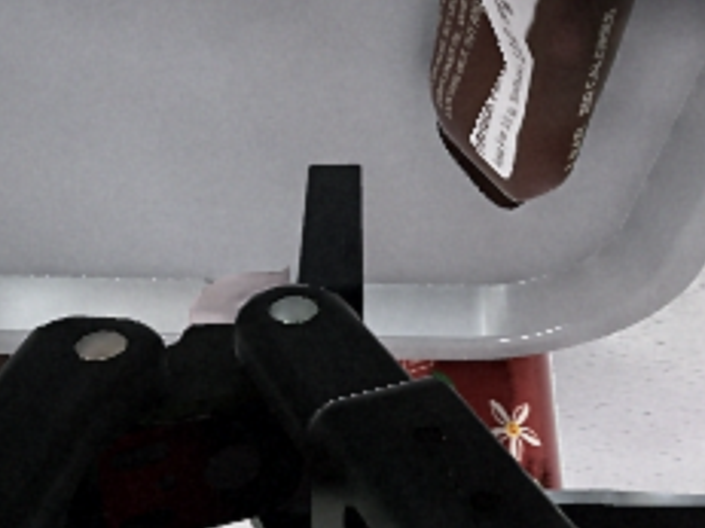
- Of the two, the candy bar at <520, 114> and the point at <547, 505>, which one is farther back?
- The farther one is the candy bar at <520, 114>.
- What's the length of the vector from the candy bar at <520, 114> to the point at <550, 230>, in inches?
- roughly 4.0 inches
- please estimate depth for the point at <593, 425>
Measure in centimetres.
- Its depth is about 46.4 centimetres.
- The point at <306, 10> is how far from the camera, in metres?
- Close to 0.249 metres.
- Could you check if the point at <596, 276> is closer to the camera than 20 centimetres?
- no
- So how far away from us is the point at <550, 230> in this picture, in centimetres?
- Close to 32.7 centimetres.
